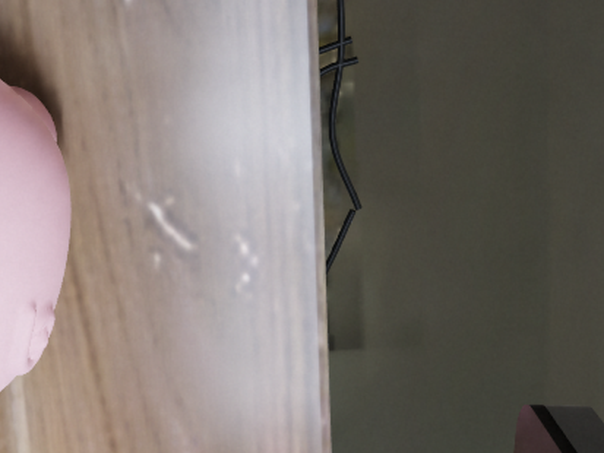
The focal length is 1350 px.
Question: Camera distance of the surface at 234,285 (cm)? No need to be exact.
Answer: 47 cm.

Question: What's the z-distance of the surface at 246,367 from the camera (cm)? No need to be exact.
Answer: 48 cm.

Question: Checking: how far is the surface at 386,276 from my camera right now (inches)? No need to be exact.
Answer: 56 in.

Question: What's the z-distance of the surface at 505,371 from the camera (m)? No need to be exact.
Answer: 1.46 m.

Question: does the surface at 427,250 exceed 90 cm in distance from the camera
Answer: Yes.

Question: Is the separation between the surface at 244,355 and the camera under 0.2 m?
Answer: No.

